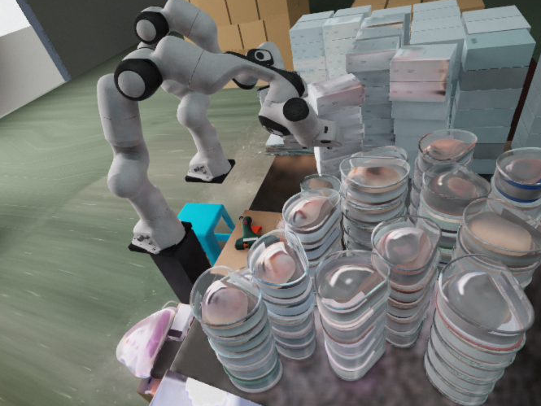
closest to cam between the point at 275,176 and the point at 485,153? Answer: point at 485,153
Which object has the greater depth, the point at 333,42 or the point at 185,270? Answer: point at 333,42
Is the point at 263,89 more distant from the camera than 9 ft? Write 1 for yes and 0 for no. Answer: 0
